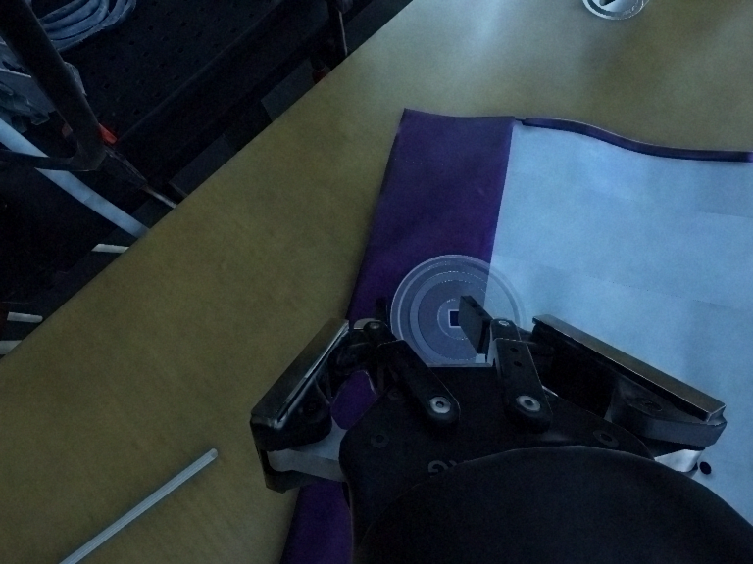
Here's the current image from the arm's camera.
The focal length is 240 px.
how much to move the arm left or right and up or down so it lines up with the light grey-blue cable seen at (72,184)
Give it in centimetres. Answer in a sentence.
Adjust 28.8 centimetres to the left and 8.4 centimetres up.
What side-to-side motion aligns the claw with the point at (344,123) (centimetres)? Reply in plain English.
6.4 centimetres to the left to line up with the point at (344,123).
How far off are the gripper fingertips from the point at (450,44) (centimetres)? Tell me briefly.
27.8 centimetres, roughly.
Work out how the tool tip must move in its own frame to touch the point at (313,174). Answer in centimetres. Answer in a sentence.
In the end effector's own frame, reaching the point at (313,174) takes a move of 9.1 centimetres to the left, 9.3 centimetres up and 8.6 centimetres forward.
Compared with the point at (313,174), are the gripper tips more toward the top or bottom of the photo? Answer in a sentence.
The gripper tips are nearer the bottom of the photo than the point at (313,174).
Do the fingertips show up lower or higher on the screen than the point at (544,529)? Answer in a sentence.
In the picture, the fingertips appear higher than the point at (544,529).
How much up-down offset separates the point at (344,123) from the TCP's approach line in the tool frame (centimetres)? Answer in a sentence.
I'd say 14.1 centimetres up.
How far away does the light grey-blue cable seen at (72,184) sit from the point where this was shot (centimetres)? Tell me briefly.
About 20.3 centimetres.
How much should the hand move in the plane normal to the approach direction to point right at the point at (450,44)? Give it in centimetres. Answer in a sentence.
To center the point at (450,44) on the tool axis, the gripper moves 4.3 centimetres to the right and 22.2 centimetres up.
